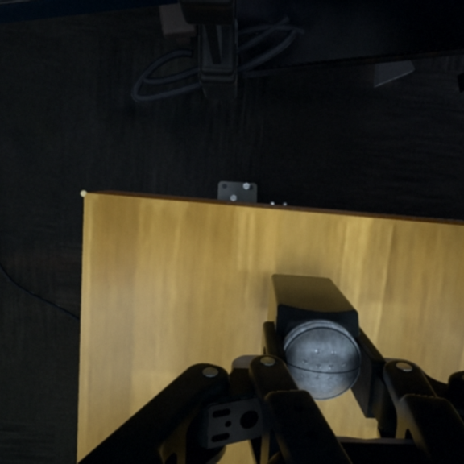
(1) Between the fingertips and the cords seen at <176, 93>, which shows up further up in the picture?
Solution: In the picture, the cords seen at <176, 93> appears further up.
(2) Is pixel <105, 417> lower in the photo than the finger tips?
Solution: Yes.
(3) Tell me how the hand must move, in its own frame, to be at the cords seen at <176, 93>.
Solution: 7.6 cm to the left, 13.2 cm up and 12.2 cm forward, gripper frame.
